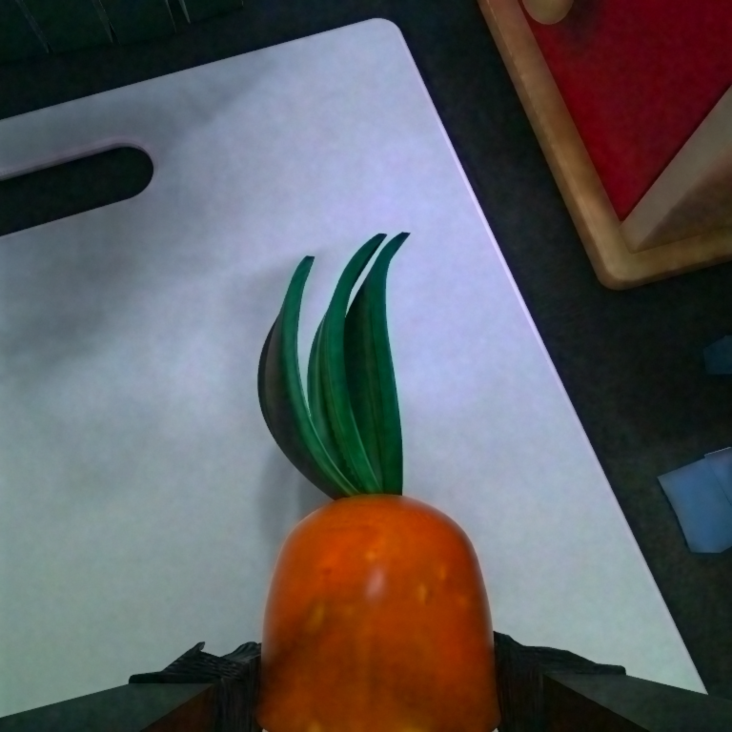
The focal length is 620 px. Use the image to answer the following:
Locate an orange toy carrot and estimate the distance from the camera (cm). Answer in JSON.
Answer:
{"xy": [364, 657], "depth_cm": 8.8}

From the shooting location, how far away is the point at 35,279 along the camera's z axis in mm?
194

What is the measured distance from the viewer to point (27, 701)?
0.160 metres

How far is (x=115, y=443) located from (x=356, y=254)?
9.8 cm

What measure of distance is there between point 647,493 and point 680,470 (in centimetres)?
1.2

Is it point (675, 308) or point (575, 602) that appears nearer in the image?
point (575, 602)

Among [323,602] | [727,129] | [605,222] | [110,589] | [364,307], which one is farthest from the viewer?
[605,222]

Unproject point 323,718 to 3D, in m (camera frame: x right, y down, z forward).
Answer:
(-0.006, 0.049, 0.087)

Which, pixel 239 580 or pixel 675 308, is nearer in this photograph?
pixel 239 580

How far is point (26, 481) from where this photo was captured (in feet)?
0.578

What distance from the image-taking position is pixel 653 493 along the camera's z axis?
7.20 inches

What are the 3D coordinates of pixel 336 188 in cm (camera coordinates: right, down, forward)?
(-1.0, -5.9, 20.5)

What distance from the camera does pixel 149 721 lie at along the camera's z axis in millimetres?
68

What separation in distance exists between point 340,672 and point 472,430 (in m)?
0.103

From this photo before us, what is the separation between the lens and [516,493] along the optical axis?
0.581ft

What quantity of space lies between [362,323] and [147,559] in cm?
9.9

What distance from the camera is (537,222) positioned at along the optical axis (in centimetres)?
20.8

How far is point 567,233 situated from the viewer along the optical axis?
0.207m
